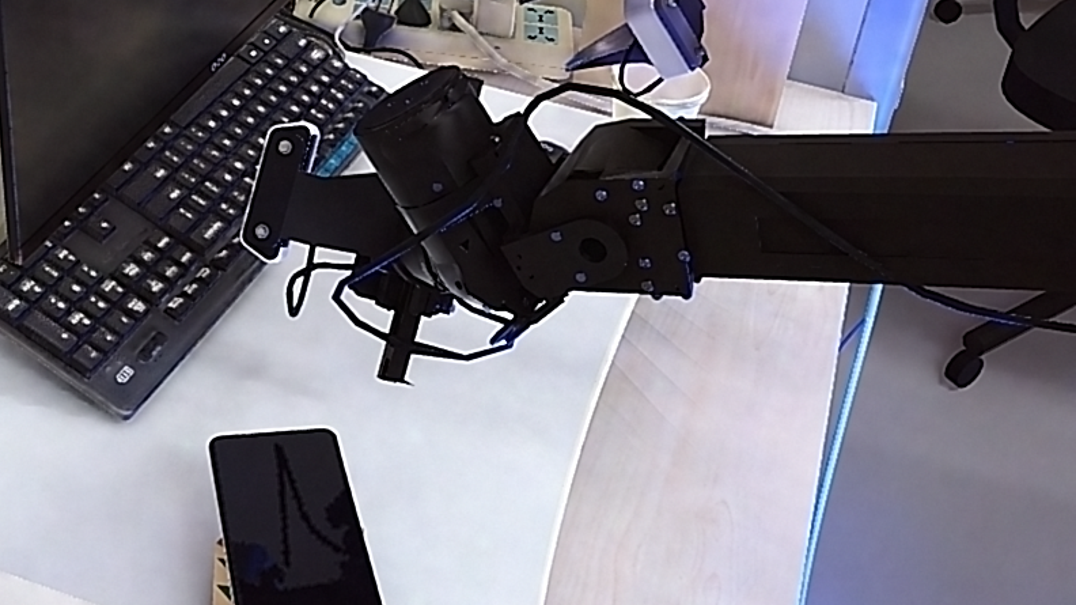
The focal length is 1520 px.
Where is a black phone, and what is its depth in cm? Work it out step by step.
Location: (303, 571)
Edges: (224, 550), (361, 528)
Apparent span = sqrt((361 - 224)**2 + (550 - 528)**2) = 139 px
Real span ~ 7.2 cm
Depth = focal length * real span / apparent span = 1520 * 7.2 / 139 = 78.7 cm
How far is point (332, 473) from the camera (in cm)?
82.0
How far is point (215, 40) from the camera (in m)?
1.137
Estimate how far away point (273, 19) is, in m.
1.286
